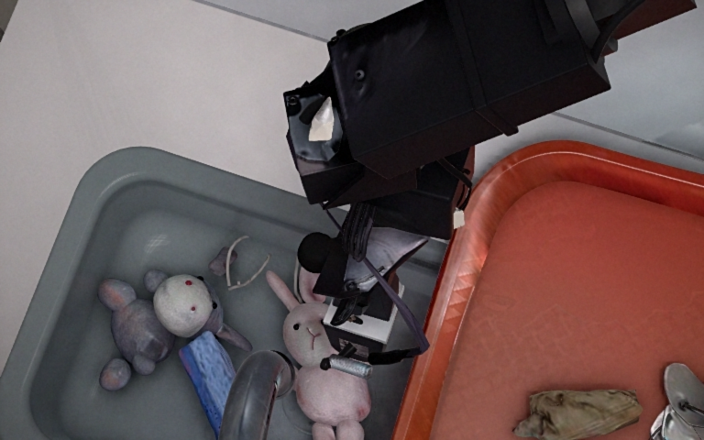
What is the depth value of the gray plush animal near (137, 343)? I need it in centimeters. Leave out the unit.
87.0

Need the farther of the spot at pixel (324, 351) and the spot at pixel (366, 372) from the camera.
spot at pixel (324, 351)

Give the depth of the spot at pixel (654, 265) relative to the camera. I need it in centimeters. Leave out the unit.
82.8

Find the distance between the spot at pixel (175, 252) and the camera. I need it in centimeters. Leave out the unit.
90.8

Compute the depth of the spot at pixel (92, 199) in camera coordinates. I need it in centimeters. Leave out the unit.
85.1

